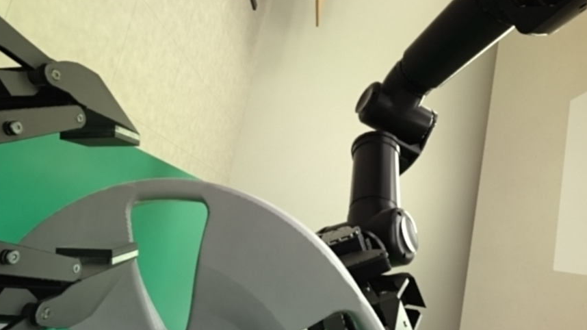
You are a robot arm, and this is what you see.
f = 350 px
**Measure the gray wheel at pixel (263, 289) to the surface at (200, 262), straight line. Spell it out.**
Four centimetres.

**Find the real distance, not the image one, between the surface at (0, 111) and the surface at (11, 61). Spell it out.**
One hundred forty-seven centimetres.

**How far is the surface at (200, 262) from where the picture was taken? Spell it out.**
Twenty-one centimetres.

**I want the one farther from the camera, the gray wheel at pixel (263, 289) or the surface at (96, 306).**
The gray wheel at pixel (263, 289).

**Could you figure out which of the surface at (0, 111) and the surface at (71, 120) is farther away?**
The surface at (71, 120).

**Distance of the surface at (92, 57) from the lens? Spell it out.**
One hundred fifty-six centimetres.

